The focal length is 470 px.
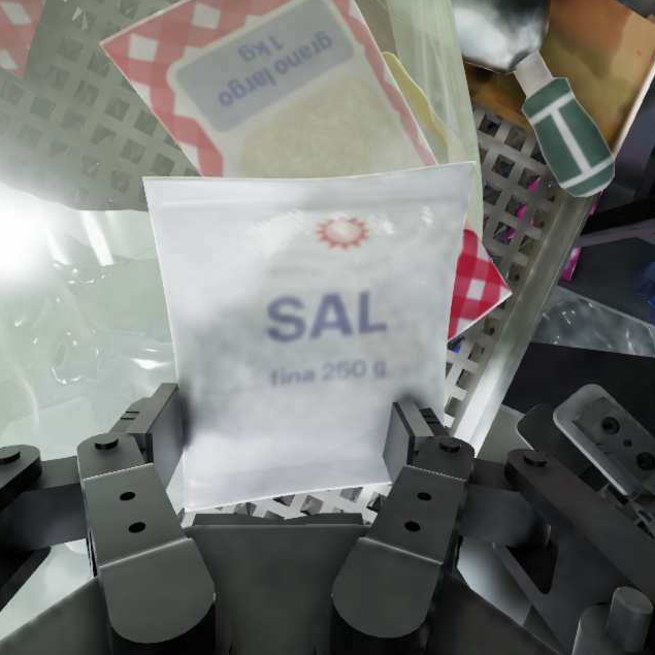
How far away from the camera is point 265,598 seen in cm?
6.7

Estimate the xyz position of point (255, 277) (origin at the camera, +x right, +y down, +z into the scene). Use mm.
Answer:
(-20, -14, 131)

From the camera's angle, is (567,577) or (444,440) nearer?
(567,577)

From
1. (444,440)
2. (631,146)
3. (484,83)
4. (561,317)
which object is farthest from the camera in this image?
(561,317)

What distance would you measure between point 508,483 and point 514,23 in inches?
12.54

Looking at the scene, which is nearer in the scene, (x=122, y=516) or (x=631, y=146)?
(x=122, y=516)

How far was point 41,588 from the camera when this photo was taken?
0.988 ft

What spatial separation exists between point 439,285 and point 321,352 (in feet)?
0.138

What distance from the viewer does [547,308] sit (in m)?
1.305

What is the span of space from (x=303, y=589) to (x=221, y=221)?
0.344ft

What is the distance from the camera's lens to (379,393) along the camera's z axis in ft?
0.445

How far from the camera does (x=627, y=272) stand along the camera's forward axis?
114.5 cm

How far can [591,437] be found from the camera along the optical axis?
6.84 inches

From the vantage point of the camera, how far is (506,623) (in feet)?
0.214

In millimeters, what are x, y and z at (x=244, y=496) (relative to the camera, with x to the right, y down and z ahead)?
(-27, 55, 151)

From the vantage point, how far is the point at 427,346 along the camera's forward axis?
14.1cm
